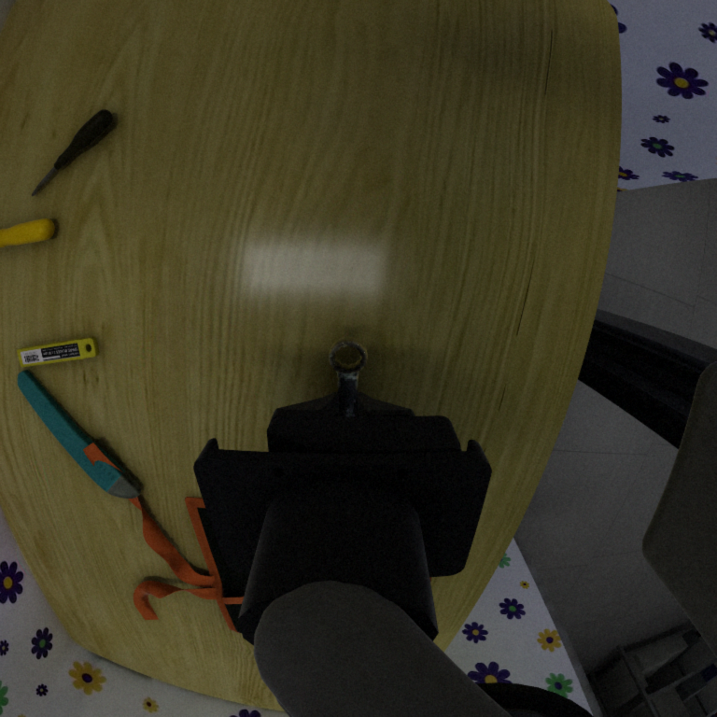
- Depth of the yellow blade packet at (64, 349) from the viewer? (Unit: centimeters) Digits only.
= 22.6
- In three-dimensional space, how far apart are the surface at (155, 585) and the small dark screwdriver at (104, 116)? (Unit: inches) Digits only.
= 16.4
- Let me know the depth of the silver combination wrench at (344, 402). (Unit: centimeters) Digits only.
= 21.4
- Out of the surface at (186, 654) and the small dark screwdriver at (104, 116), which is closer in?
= small dark screwdriver at (104, 116)
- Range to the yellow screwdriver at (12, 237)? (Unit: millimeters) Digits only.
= 190
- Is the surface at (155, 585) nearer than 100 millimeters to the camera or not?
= no
